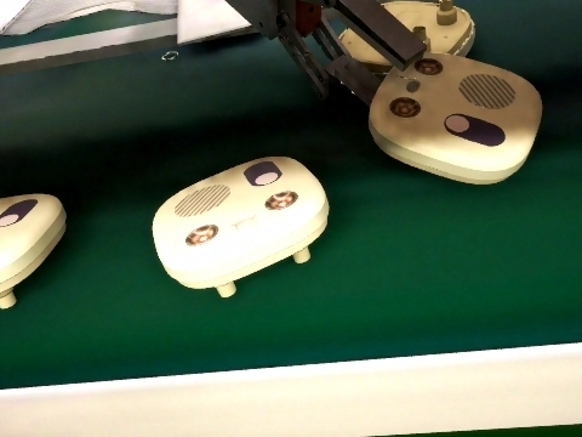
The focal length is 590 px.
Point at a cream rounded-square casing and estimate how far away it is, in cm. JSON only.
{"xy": [490, 128], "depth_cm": 37.4}
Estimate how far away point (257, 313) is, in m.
0.343
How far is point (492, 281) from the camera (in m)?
0.328
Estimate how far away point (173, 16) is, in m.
0.639
